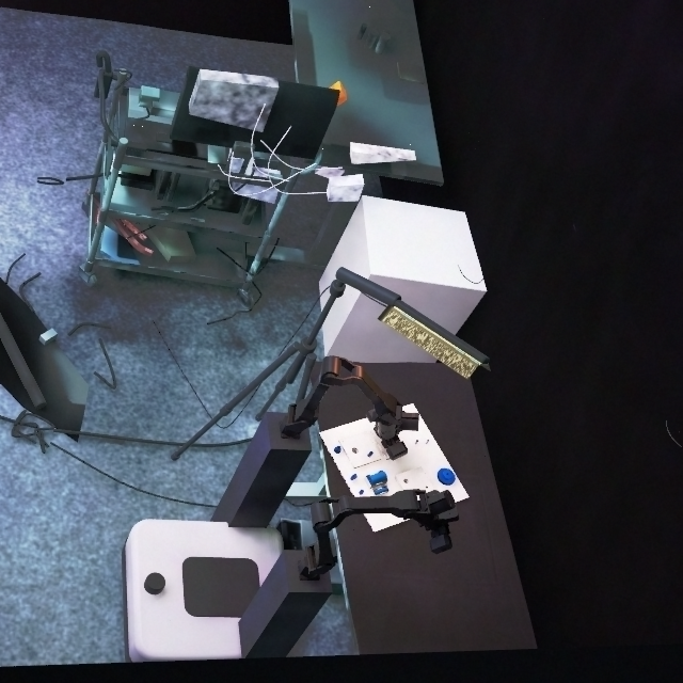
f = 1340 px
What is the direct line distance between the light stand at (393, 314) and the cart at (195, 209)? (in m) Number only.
1.45
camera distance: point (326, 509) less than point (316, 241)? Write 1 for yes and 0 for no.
1
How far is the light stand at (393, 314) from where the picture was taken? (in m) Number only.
4.03
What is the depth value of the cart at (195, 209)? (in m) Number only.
5.21
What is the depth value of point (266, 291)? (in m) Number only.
5.71
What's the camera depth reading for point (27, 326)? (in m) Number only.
5.22
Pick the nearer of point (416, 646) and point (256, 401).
point (416, 646)
